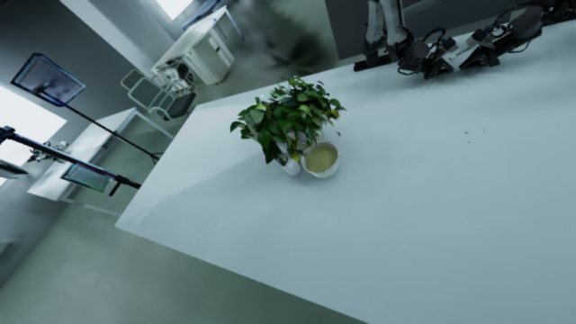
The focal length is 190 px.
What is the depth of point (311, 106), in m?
0.71
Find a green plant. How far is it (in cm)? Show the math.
Position in the image: (276, 132)
Endpoints: (262, 148), (318, 84)
Size in pixels = sqrt((318 - 262)**2 + (148 - 84)**2) = 85 px
Real size ~ 30.3 cm
Distance from the camera = focal length * real size / size in pixels = 190 * 30.3 / 85 = 67.7 cm
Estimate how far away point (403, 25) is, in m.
0.73
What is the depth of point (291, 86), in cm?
84.6
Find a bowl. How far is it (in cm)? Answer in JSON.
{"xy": [323, 144], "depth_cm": 83.7}
